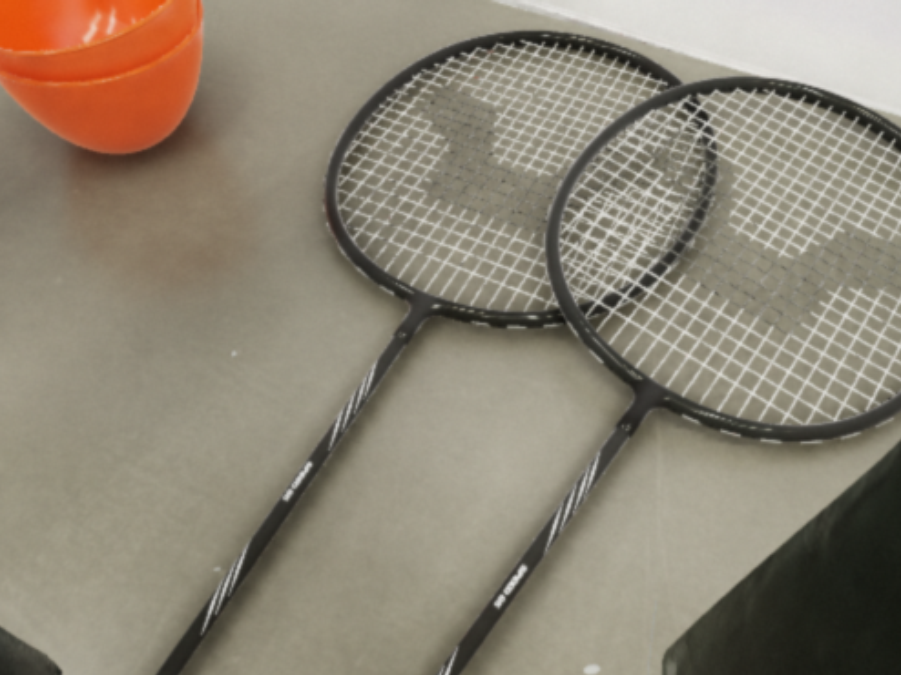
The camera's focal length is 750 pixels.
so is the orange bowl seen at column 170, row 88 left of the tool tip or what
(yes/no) yes
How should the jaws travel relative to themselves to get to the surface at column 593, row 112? 11.0 cm right, 15.7 cm up, 38.7 cm forward
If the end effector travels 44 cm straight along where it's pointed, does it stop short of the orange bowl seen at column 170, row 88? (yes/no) no
